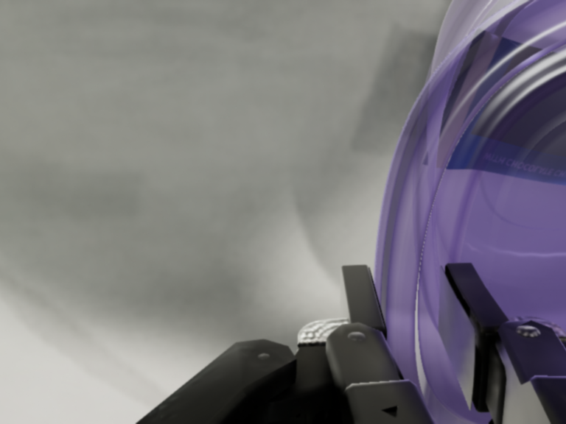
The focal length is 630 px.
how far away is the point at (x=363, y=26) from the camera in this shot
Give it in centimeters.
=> 21.6 cm
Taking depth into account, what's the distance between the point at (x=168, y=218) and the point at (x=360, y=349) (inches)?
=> 6.2 in
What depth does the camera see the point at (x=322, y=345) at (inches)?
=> 5.2 in
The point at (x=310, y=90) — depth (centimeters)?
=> 22.9 cm
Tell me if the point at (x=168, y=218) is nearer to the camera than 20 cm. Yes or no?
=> No
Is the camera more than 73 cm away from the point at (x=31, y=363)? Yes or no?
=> No
